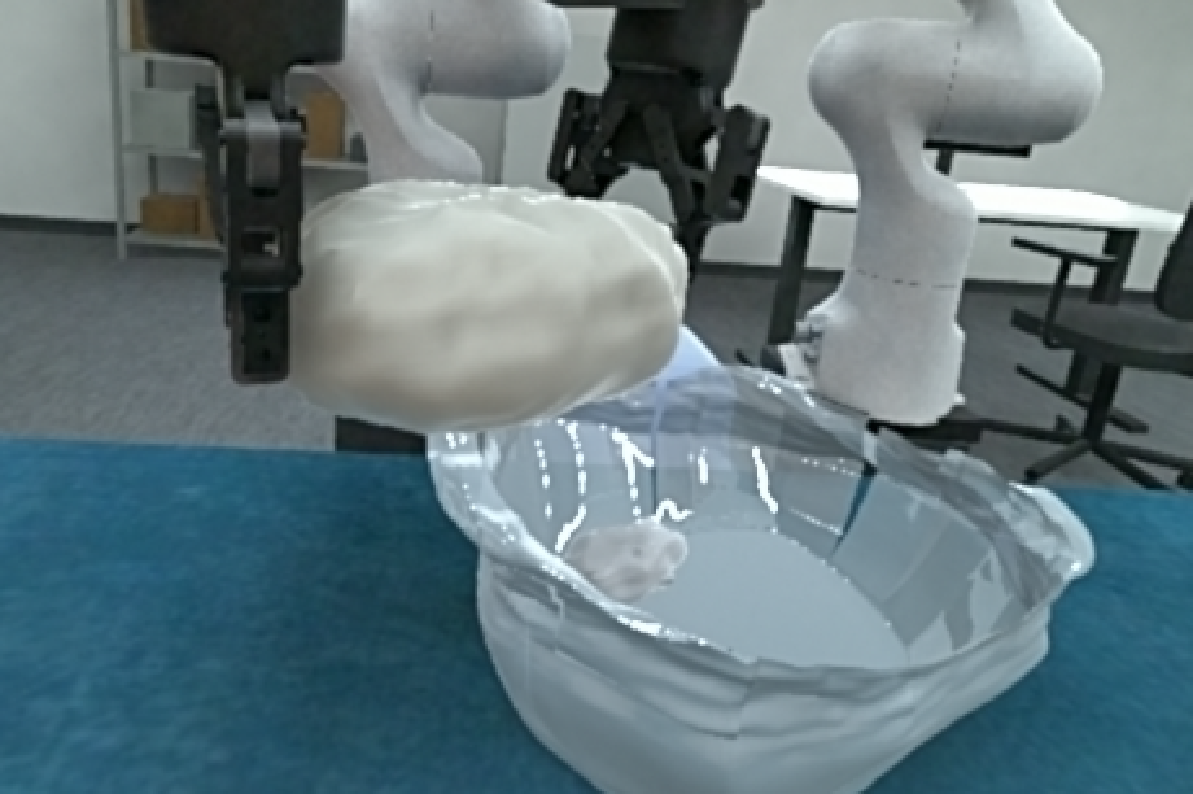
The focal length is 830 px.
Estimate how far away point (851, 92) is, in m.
0.796
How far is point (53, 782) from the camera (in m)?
0.371
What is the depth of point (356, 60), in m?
0.745
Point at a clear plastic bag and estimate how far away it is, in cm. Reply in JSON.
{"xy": [802, 704], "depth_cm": 32.7}
